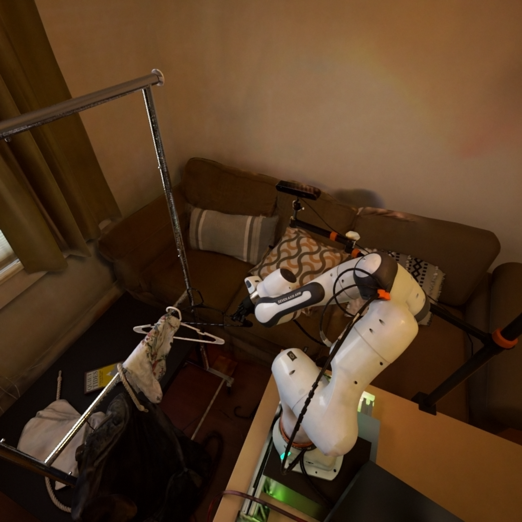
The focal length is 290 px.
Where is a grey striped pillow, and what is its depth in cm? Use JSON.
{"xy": [246, 234], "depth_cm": 185.7}
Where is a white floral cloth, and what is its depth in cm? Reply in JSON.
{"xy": [147, 377], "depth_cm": 107.0}
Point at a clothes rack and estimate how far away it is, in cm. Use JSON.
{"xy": [50, 112], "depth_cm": 52.6}
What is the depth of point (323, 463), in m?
0.829
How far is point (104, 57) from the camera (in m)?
1.597
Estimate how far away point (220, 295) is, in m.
1.726
